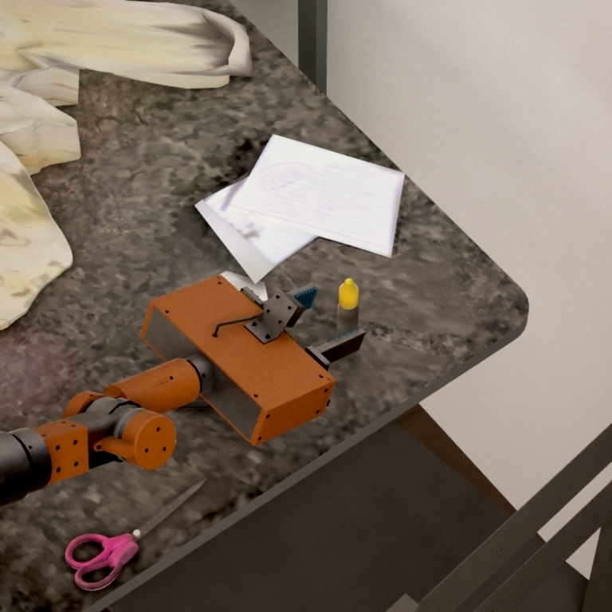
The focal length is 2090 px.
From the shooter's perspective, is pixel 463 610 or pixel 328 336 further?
pixel 463 610

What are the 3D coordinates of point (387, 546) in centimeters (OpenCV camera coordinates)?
(8.7, 25.6, 222.1)

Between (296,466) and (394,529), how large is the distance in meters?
0.33

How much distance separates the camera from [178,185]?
212.7cm

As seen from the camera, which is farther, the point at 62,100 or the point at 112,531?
the point at 62,100

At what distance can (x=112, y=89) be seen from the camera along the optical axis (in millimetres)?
2203

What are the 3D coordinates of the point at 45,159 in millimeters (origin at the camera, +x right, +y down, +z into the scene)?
(-267, -149, 2132)

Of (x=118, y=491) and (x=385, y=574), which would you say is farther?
(x=385, y=574)

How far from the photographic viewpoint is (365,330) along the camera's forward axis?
2.02 m

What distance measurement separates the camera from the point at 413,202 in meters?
2.11

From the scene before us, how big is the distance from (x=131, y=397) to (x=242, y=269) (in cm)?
34.2

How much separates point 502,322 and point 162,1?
552 millimetres

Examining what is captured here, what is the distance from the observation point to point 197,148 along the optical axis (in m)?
2.15

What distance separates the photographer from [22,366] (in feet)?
6.55

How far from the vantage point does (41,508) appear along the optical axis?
1.90 m

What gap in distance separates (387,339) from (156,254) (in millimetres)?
250

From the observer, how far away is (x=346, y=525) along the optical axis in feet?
7.34
